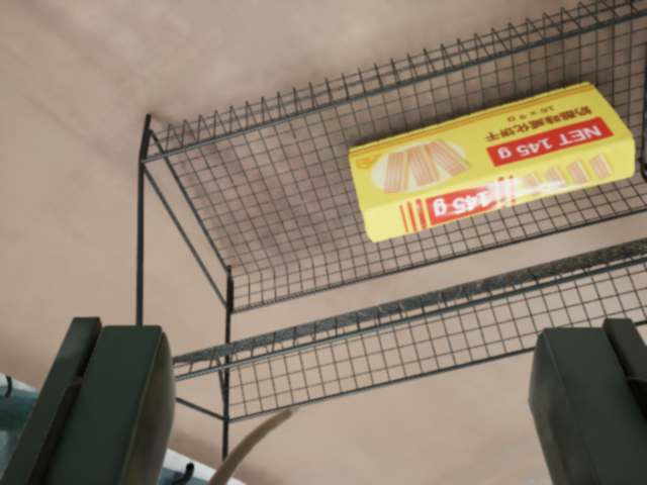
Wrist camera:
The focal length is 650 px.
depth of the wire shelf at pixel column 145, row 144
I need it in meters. It's 0.481 m away.
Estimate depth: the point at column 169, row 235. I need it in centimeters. Depth: 59.9 cm.
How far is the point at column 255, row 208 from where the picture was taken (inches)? Maybe 23.0 in.
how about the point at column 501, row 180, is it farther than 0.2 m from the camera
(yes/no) yes
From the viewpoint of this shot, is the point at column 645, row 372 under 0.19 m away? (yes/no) yes
